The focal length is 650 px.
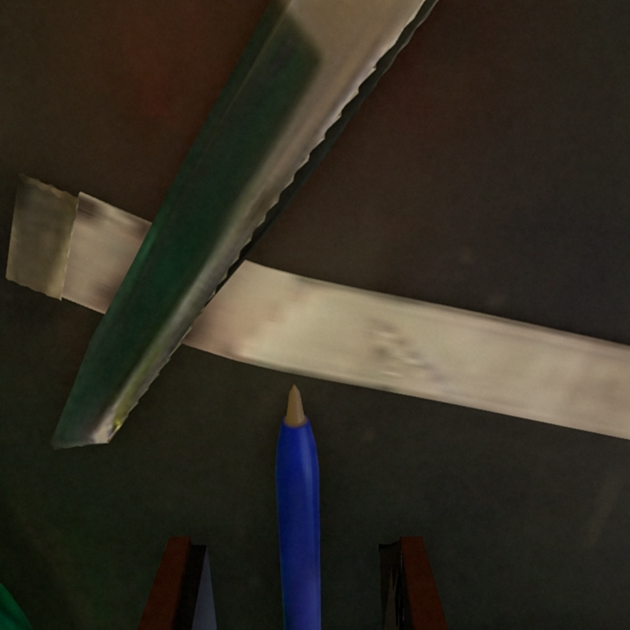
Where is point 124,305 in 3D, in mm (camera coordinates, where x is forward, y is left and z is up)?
(103, 30, 1)

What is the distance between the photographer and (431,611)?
0.109m

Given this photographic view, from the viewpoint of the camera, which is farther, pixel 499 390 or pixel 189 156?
pixel 499 390

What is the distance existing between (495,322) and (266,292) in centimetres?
3.9

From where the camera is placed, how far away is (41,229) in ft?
0.330

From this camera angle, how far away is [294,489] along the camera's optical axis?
0.391 feet

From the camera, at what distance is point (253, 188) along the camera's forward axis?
0.092 meters

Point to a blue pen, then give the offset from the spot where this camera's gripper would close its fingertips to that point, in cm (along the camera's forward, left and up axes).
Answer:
(295, 592), offset (0.5, 0.0, -0.3)

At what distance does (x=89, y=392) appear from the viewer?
110 millimetres

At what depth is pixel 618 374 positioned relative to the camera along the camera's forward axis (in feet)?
0.377

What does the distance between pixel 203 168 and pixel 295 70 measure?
0.061 ft

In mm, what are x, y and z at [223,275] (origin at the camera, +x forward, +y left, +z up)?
(99, 14, 6)

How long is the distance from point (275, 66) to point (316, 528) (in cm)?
8.6

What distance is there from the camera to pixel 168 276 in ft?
0.326

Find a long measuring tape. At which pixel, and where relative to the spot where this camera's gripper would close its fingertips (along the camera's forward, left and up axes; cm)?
(568, 367), offset (-1.4, -4.8, 4.5)

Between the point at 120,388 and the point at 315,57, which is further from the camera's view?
the point at 120,388

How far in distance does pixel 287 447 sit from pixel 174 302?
34 millimetres

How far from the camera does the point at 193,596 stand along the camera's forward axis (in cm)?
11.2
